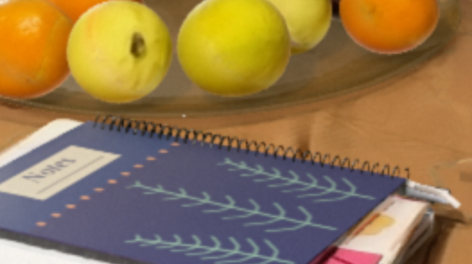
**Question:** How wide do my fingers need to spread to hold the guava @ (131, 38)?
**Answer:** About 7 cm.

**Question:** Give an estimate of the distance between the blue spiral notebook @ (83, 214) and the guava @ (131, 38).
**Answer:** About 20 cm.

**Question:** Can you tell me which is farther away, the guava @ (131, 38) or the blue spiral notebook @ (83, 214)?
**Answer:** The guava.

